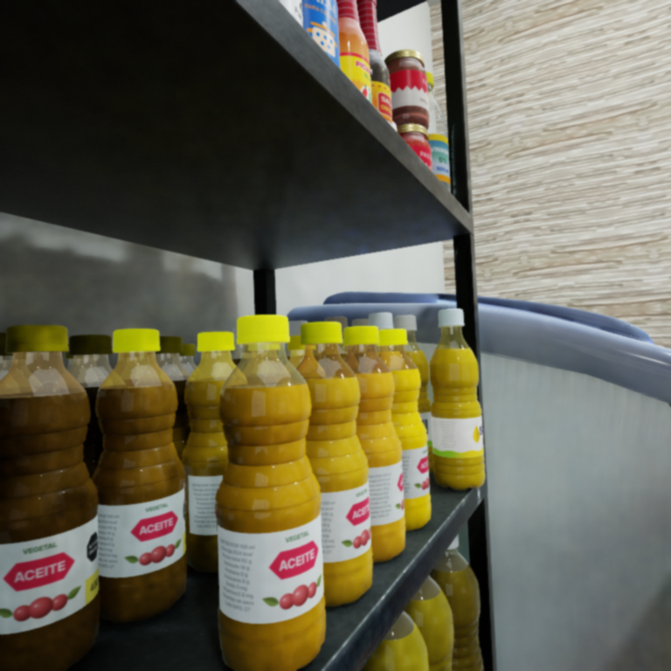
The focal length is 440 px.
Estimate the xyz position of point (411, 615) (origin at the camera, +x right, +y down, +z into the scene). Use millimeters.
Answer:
(87, 319, 506)

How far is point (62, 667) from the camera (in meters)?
0.244

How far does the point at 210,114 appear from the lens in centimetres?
30.1

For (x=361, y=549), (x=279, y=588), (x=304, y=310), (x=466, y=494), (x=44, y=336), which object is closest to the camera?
(x=279, y=588)

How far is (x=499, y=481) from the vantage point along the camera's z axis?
0.645 m

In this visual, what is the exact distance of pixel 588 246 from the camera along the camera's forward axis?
6.212 feet

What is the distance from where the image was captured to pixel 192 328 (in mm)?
755

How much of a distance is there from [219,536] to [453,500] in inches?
13.41

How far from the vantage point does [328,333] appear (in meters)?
0.323

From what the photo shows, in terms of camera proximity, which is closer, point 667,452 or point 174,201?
point 174,201

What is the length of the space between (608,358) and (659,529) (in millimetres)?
217

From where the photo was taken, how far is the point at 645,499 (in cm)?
55.7

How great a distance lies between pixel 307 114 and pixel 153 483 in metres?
0.274

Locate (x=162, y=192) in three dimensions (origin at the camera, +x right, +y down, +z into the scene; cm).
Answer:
(-16.9, -14.0, 43.5)

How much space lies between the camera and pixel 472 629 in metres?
0.568

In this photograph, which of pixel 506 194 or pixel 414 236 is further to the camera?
pixel 506 194

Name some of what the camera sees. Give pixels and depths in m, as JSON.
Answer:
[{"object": "tall oil bottle", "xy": [459, 381], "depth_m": 0.545}]

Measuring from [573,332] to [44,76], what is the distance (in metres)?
0.622
